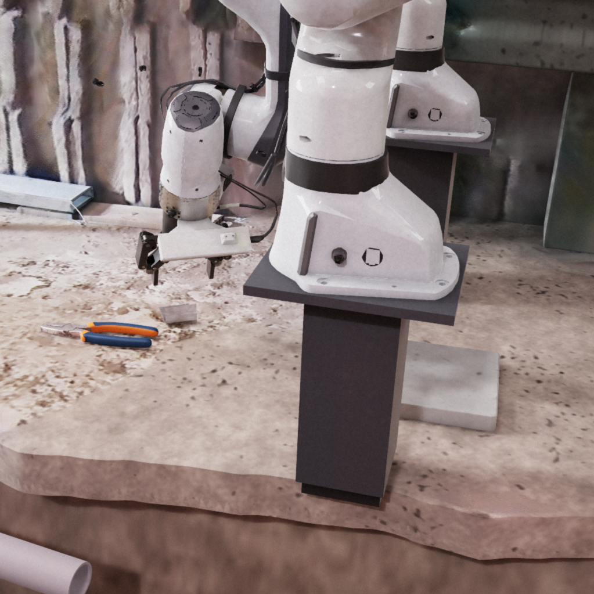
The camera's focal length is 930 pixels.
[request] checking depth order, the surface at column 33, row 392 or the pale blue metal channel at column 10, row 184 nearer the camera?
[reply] The nearer one is the surface at column 33, row 392.
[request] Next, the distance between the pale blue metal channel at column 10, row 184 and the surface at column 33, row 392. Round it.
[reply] About 3 ft.
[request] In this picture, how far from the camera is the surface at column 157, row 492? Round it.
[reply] 4 ft or so.
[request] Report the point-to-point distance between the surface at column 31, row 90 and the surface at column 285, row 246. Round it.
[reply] Approximately 4 ft.
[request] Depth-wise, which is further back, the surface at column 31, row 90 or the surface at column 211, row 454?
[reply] The surface at column 31, row 90 is the farther one.
